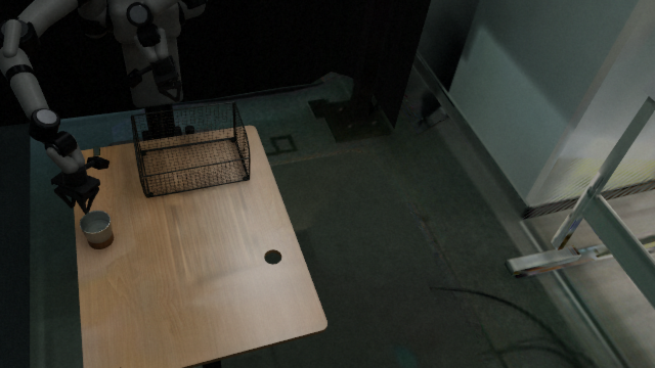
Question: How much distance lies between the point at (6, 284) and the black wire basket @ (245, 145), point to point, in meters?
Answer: 1.12 m

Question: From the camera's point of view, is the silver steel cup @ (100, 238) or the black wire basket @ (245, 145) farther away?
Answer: the black wire basket

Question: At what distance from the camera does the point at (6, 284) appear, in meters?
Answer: 2.08 m

